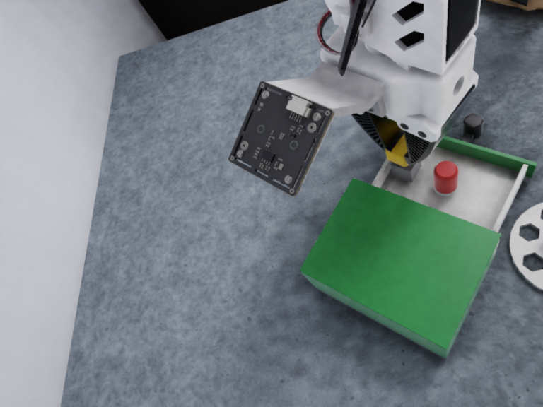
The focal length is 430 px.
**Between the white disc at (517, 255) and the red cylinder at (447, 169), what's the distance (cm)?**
6.8 centimetres

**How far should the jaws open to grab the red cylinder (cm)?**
1.5 centimetres

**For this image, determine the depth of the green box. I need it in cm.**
25.4 centimetres

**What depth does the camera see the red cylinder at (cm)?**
27.5 centimetres

